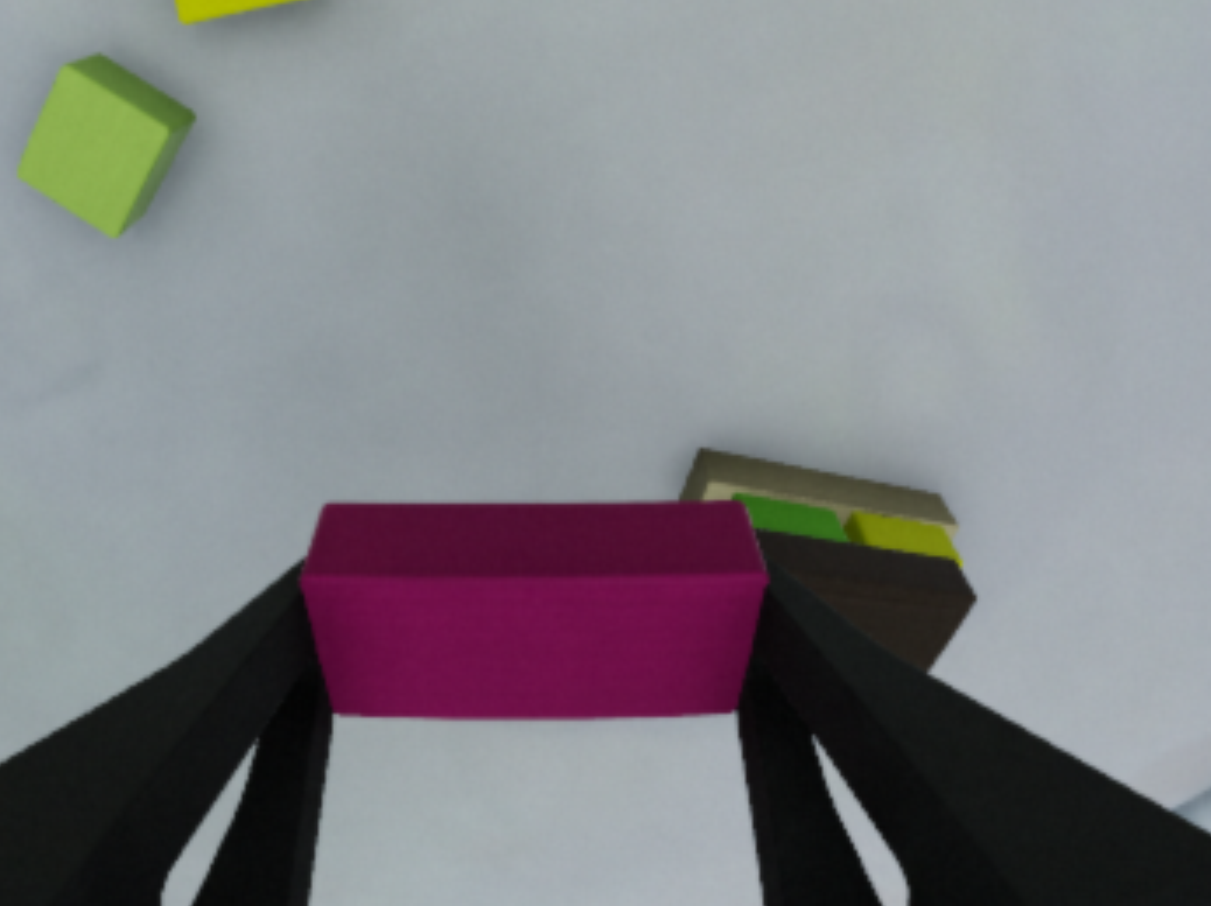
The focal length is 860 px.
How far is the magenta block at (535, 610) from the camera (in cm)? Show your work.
Actual size ≈ 5.5 cm
Edge pixels: (308, 614), (758, 608)
Apparent size = sqrt((758 - 308)^2 + (614 - 608)^2) = 450 px
Distance = focal length * actual size / apparent size = 860 * 5.5 / 450 = 10.5 cm
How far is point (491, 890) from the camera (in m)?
0.33
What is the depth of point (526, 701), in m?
0.11
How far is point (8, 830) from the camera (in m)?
0.05
